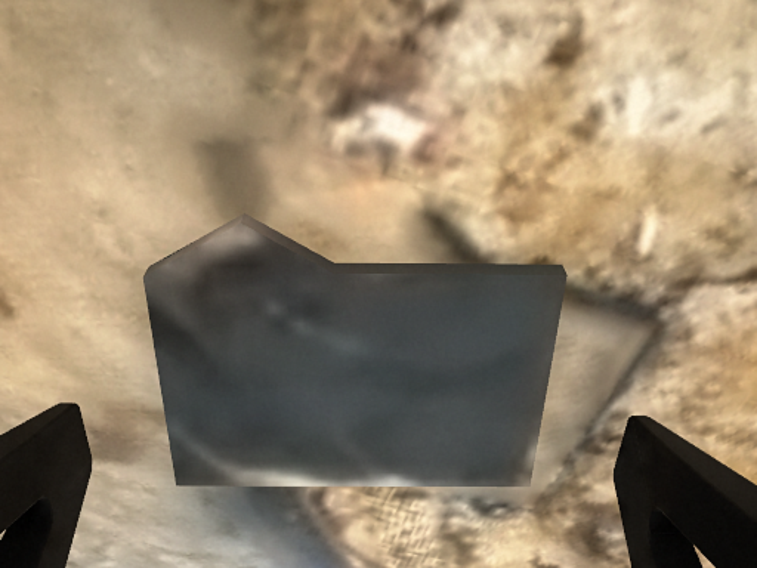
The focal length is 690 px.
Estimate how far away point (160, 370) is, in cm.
12.6
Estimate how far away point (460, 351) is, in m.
0.124
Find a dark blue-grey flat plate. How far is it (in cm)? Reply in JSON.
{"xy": [376, 357], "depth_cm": 12.4}
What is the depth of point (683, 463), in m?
0.093
